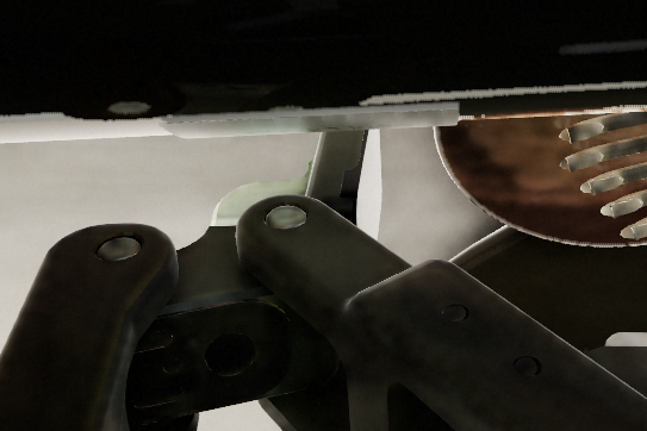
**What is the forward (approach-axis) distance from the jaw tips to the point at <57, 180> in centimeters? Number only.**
1

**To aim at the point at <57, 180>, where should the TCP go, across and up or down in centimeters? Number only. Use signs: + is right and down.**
(-11, 2)

